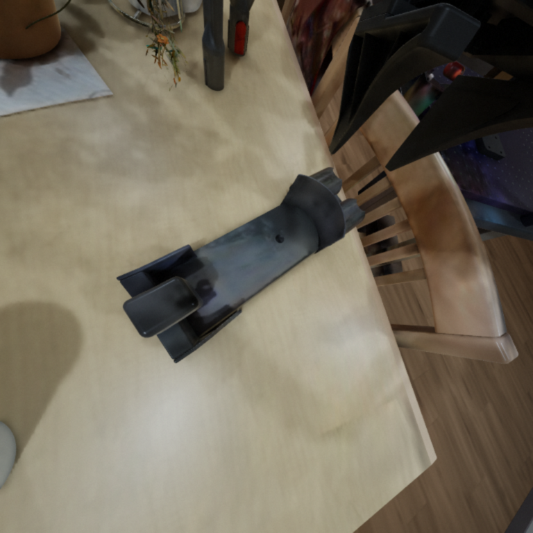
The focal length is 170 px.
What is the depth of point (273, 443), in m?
0.205
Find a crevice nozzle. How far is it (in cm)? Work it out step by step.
Location: (212, 68)
Edges: (202, 45), (224, 45)
Apparent size = 224 - 202 = 22 px
Real size ≈ 3.4 cm
Distance from the camera = focal length × real size / apparent size = 170 × 3.4 / 22 = 26.3 cm
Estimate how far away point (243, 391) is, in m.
0.209
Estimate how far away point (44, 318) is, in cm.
17.5
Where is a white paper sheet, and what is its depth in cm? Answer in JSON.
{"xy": [35, 80], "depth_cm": 22.3}
